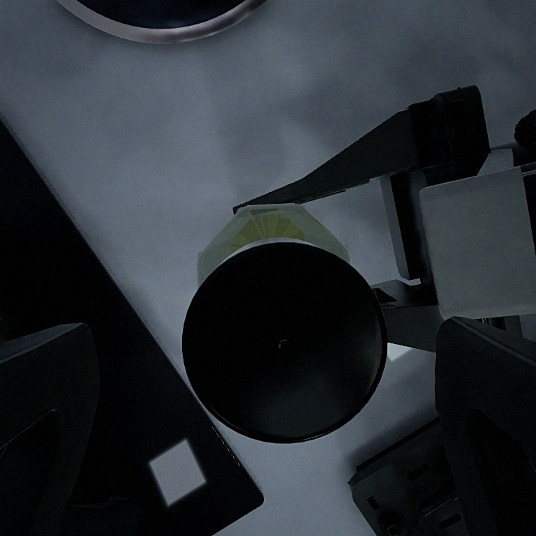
- How far does pixel (525, 156) sit to either side of the jaws?
- 10.2 centimeters right
- Verify: TCP axis passes within 2.1 centimeters of pixel (286, 190).
- yes
- In which direction and by how much should the end effector translate sideways to align with pixel (115, 0)?
- 9.1 centimeters left
- what depth is pixel (115, 0) at
- ~26.8 centimeters
